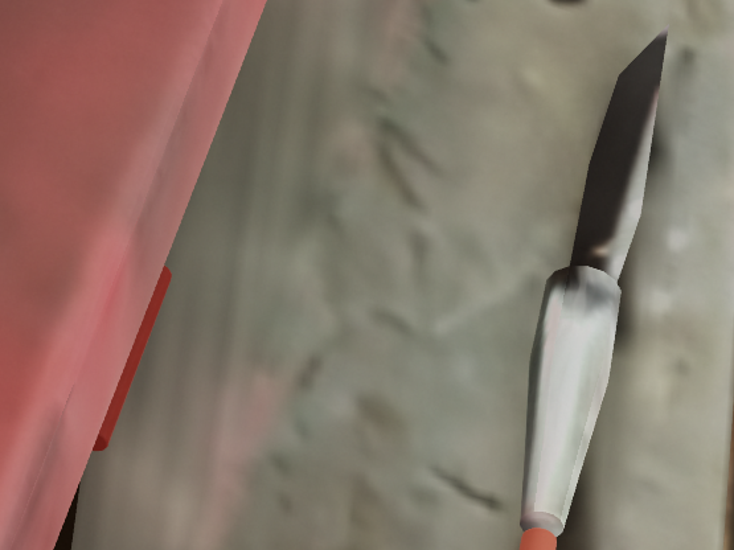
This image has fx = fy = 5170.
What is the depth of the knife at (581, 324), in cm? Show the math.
Real span ≈ 1.8 cm
Endpoints: (538, 316), (614, 331)
Apparent span = sqrt((614 - 538)^2 + (331 - 316)^2) = 77 px
Depth = focal length * real span / apparent span = 5170 * 1.8 / 77 = 120.9 cm
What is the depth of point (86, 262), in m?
1.069
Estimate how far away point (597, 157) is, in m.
1.241
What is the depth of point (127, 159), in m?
1.086
